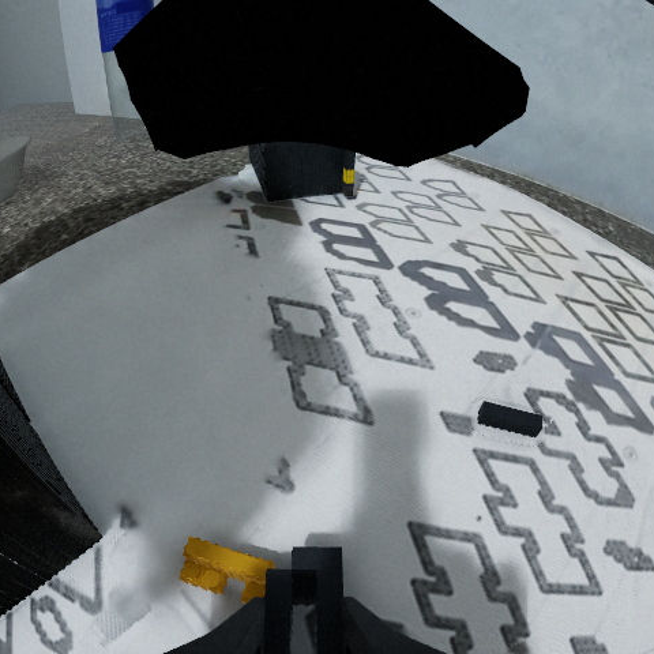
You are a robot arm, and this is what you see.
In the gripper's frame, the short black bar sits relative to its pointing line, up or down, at 0.043 m up.
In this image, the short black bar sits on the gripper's right.
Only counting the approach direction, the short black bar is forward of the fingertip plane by 0.063 m.
